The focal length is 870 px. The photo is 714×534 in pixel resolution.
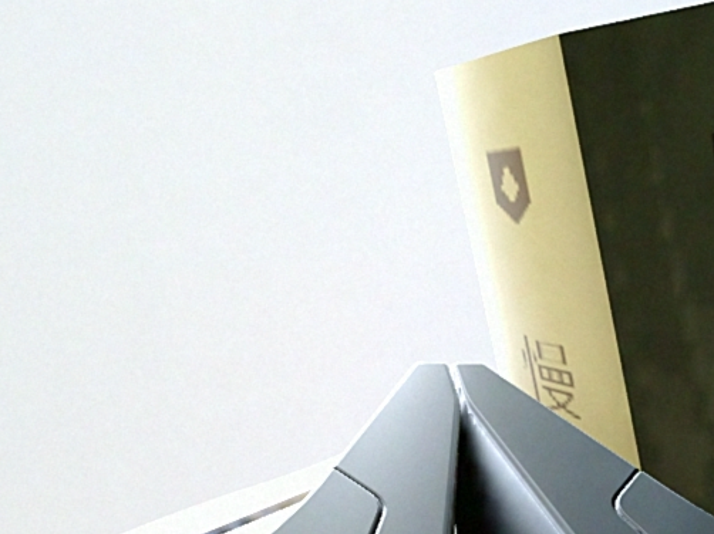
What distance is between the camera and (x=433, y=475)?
0.240 feet

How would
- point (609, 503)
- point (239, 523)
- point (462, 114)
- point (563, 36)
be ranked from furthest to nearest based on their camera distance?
point (239, 523) > point (462, 114) > point (563, 36) > point (609, 503)

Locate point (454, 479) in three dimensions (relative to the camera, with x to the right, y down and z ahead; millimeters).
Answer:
(8, 18, 73)

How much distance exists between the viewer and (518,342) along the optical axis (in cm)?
13.0

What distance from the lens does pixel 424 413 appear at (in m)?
0.09

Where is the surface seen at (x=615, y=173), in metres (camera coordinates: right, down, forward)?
(0.032, -0.012, 0.109)

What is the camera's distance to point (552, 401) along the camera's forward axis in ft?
0.41

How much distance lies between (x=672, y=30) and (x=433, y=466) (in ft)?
0.23

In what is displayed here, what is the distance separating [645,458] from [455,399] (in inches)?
1.44

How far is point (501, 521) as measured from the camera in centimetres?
8.0

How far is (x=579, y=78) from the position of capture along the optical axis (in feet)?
0.35

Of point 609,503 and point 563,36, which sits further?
point 563,36

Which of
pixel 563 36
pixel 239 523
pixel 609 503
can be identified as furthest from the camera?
pixel 239 523

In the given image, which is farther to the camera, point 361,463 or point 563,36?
point 563,36

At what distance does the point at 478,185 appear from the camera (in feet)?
0.42

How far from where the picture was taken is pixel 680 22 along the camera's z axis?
11.3 cm

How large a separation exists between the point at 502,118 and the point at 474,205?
0.02m

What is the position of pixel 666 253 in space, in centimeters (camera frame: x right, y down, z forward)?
(4.1, -0.2, 11.4)

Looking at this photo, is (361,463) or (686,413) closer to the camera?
(361,463)

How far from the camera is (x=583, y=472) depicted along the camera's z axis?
74mm

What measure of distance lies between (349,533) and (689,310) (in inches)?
2.77
